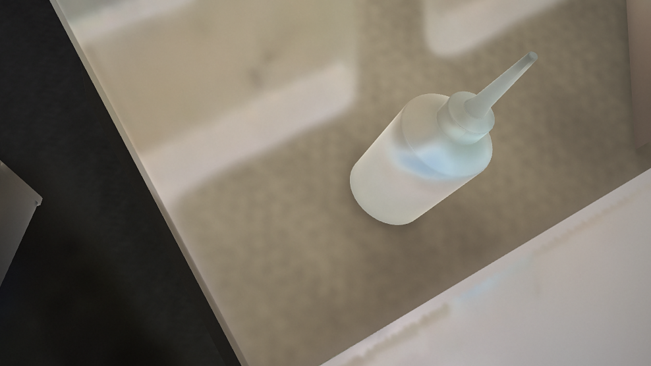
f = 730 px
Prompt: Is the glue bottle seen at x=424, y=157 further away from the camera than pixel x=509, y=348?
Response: yes

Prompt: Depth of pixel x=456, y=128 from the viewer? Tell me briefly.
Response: The depth of pixel x=456, y=128 is 40.6cm.

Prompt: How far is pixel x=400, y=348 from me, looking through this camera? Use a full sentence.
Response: From where the picture was taken, pixel x=400, y=348 is about 33.8cm away.

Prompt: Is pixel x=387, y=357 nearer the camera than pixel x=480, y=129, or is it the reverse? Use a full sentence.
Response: In this photo, of pixel x=387, y=357 and pixel x=480, y=129, the one closer to the camera is pixel x=387, y=357.

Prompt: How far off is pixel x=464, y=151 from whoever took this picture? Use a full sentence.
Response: From where the picture was taken, pixel x=464, y=151 is about 42.1cm away.

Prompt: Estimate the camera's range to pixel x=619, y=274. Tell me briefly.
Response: The distance between the lens and pixel x=619, y=274 is 37.8cm.

